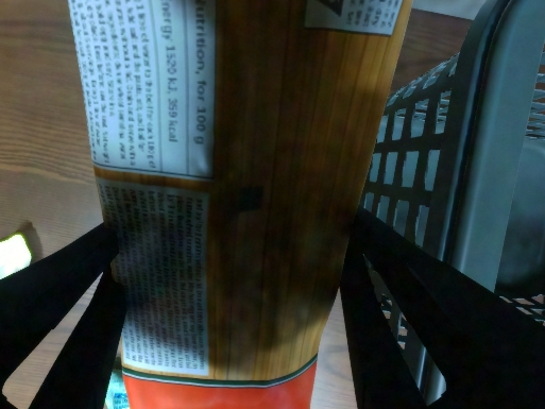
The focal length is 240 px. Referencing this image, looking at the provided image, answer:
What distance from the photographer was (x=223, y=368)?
0.095m

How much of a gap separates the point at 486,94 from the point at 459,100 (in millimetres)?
11

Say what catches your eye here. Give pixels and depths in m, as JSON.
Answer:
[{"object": "spaghetti pack", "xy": [283, 91], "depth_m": 0.055}, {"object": "dark grey plastic basket", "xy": [482, 196], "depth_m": 0.119}]

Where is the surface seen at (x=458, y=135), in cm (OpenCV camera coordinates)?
(8.0, -3.4, 12.3)

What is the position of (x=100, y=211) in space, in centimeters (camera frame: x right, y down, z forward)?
(-27.1, 0.8, 33.4)

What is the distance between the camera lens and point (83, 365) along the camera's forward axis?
0.215 feet

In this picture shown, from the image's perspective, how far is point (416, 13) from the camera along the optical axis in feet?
1.241

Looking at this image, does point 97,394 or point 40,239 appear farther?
point 40,239

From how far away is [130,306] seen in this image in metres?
0.080

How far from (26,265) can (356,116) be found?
46.5cm

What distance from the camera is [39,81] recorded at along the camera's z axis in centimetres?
27.5

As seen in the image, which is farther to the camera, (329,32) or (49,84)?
(49,84)

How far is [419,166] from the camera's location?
0.582ft

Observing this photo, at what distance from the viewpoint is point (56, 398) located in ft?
0.201

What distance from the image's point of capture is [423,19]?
38.3 cm

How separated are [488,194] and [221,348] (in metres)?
0.122

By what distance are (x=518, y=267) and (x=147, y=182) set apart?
0.573 meters

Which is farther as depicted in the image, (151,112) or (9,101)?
(9,101)
